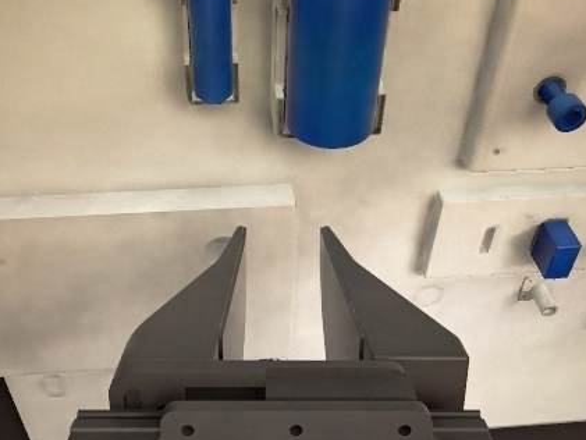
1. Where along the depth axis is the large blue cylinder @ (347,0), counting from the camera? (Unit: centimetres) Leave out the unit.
20.2
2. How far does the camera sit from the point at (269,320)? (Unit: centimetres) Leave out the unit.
32.9
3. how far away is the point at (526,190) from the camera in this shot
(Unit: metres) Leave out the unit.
0.305
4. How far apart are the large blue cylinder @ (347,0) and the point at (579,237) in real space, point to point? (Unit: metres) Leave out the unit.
0.184
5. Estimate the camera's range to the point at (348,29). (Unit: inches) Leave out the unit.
8.2
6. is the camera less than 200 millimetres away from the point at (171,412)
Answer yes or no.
yes
